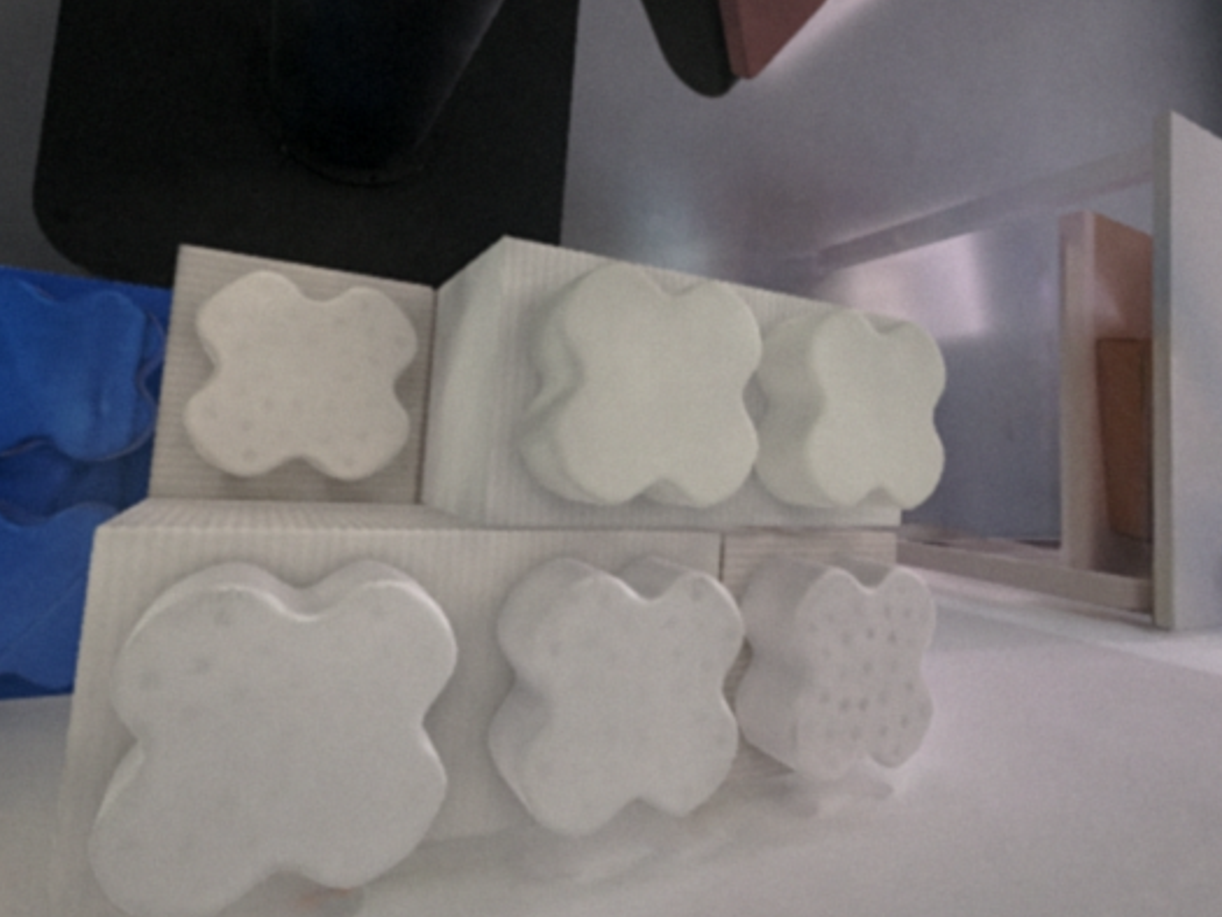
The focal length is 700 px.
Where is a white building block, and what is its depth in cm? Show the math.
Position in the image: (832, 396)
Opposite edges: (432, 376), (932, 416)
Span in the image = sqrt((932 - 432)**2 + (416 - 376)**2) = 502 px
Actual span ~ 31.7 cm
Distance = focal length * actual span / span in the image = 700 * 31.7 / 502 = 44.2 cm
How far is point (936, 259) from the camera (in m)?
1.906
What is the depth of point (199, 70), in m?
0.736
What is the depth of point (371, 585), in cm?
28.3
